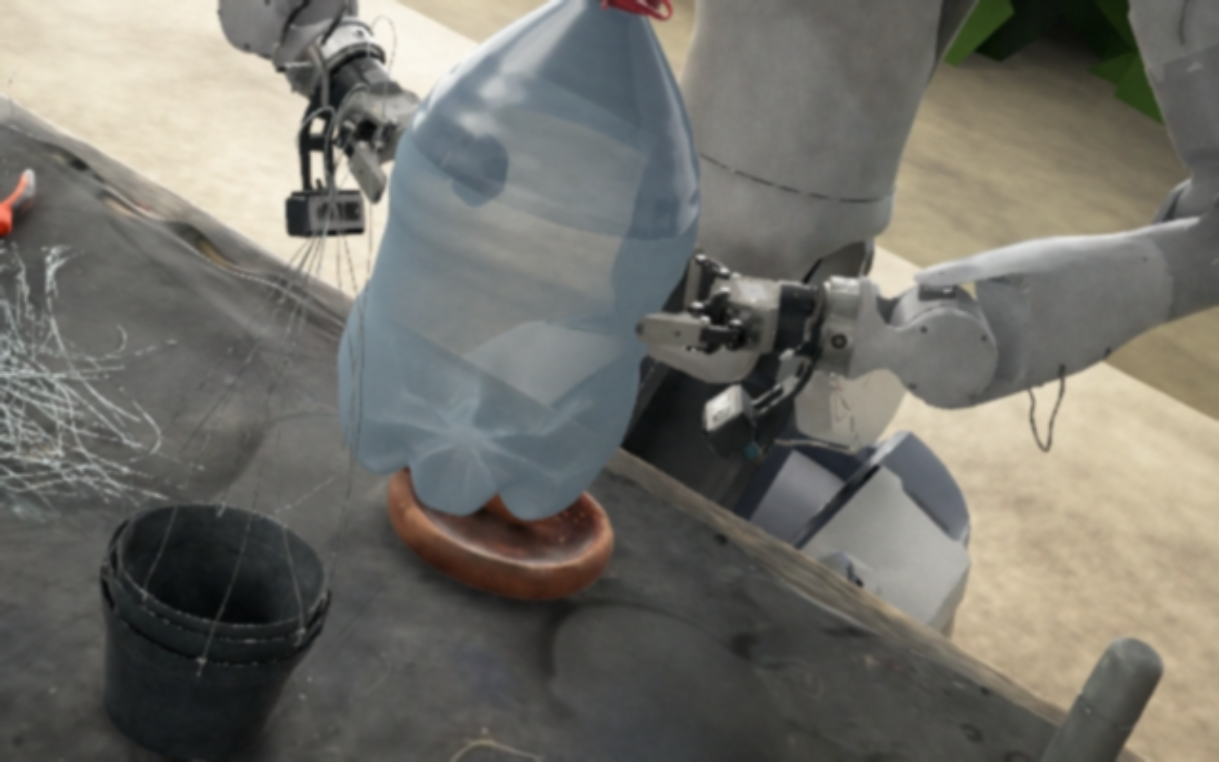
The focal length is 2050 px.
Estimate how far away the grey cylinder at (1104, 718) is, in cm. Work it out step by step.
Physical size: about 4.5 cm
Edges: (1074, 701), (1131, 734)
Apparent size = sqrt((1131 - 1074)^2 + (734 - 701)^2) = 66 px
Distance = focal length * physical size / apparent size = 2050 * 4.5 / 66 = 139.8 cm
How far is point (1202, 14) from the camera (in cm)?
166.9
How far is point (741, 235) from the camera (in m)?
1.820
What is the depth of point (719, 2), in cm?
181.6
